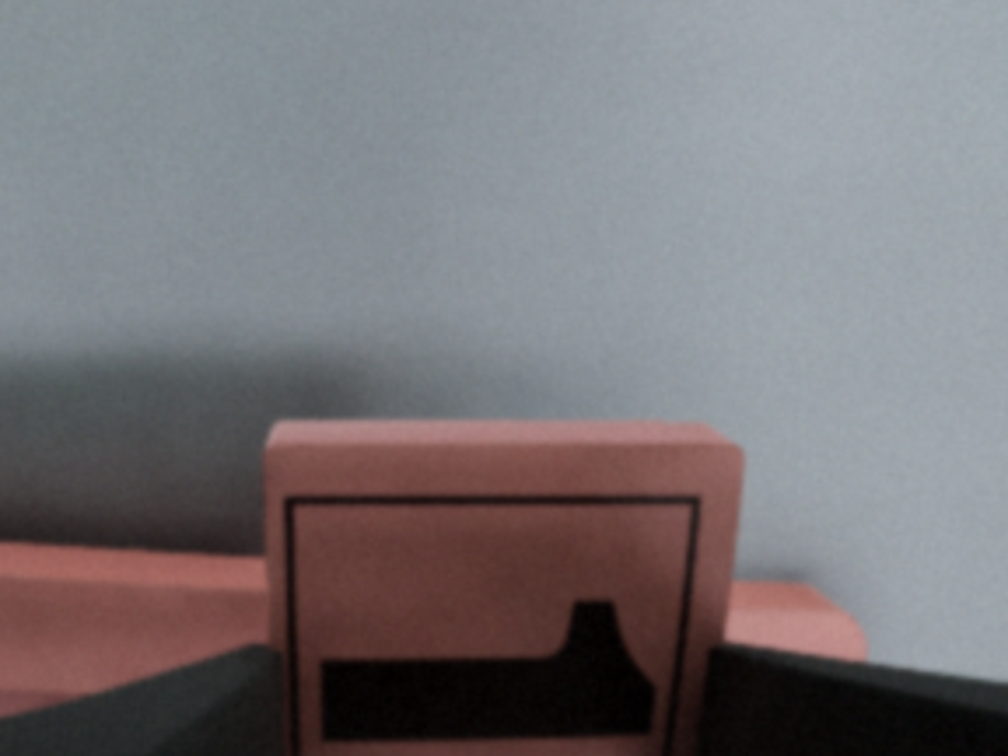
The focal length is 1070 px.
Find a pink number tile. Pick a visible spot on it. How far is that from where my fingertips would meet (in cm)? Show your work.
Where the fingertips would meet: pixel (484, 725), depth ≈ 7.6 cm
Pink number tile: pixel (474, 600), depth ≈ 6.6 cm
Forward = object depth - fingertip depth = 6.6 - 7.6 = -1.0 cm
Right of the fingertips ≈ -0.2 cm
Down from the fingertips ≈ -1.0 cm
Straight-line distance = sqrt(forward^2 + right^2 + down^2) = sqrt((-1.0)^2 + (-0.2)^2 + (-1.0)^2) = 1.4 cm
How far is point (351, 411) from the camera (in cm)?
12.5
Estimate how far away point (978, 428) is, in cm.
14.3
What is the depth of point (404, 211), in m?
0.12
